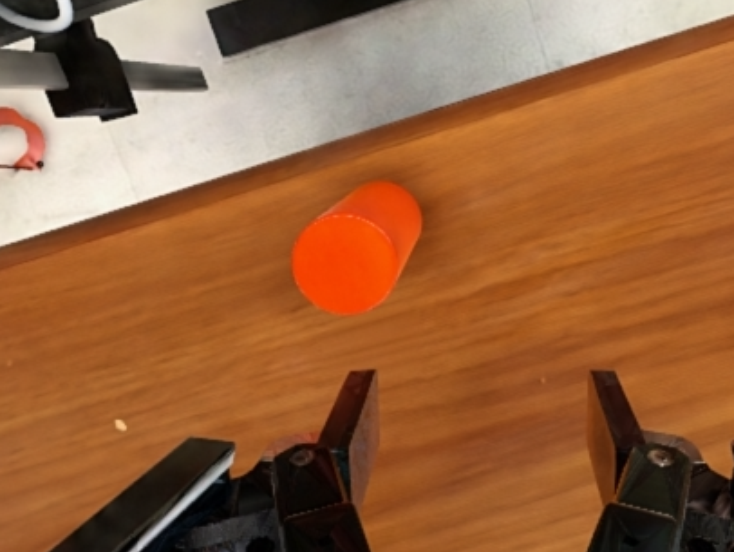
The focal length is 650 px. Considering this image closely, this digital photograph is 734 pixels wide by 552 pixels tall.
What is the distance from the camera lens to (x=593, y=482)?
25.7 centimetres

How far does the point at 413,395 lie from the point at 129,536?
15.7cm

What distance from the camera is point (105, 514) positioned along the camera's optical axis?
4.72 inches

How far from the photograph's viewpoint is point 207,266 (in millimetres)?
262

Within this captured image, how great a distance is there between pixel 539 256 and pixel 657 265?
44mm

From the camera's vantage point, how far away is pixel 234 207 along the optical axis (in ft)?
0.831

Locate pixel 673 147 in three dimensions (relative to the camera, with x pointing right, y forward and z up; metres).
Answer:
(0.110, 0.214, 0.045)

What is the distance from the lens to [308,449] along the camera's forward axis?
0.139 meters

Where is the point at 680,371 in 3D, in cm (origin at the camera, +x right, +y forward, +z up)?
(12.0, 23.7, -3.7)

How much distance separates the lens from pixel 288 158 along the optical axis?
0.255 m

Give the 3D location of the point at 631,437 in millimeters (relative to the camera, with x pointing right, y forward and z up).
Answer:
(57, 136, -34)

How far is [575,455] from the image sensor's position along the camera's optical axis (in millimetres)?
255

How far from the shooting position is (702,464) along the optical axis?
0.421 ft

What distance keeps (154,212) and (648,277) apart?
0.188 m

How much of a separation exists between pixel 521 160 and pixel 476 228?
0.031 m

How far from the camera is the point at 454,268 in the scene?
243mm

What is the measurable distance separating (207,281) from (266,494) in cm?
14.0
